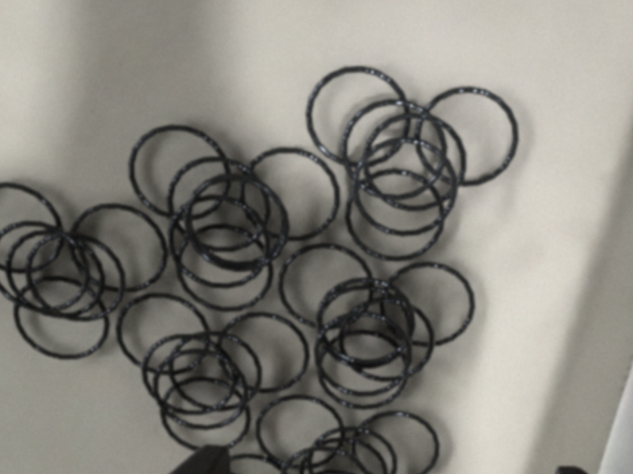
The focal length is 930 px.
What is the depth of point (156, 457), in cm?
20.2
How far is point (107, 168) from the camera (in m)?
0.175
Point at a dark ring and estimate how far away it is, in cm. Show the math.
Location: (216, 426)
Edges: (152, 389), (249, 389)
Size in the image = 249 - 152 = 97 px
Real size: about 1.9 cm
Distance = focal length * real size / size in the image = 930 * 1.9 / 97 = 18.2 cm
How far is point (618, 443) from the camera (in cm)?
19.1
